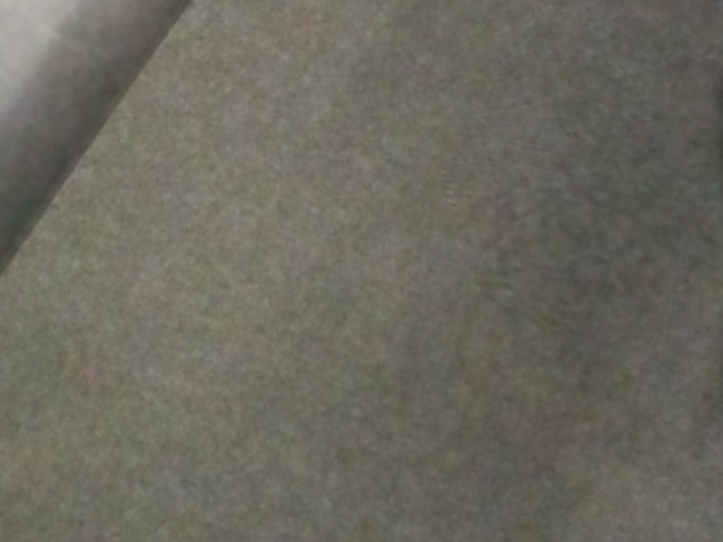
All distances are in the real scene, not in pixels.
Distance (the point at column 480, row 202, the point at column 594, row 512): 11.0 centimetres
depth to the point at column 79, row 224: 48.8 centimetres
the point at column 393, row 98 depth (from camera): 47.1 centimetres
depth of the point at column 594, row 512: 46.0 centimetres
3D dist the point at column 301, row 77 to the point at column 79, row 224: 9.8 centimetres
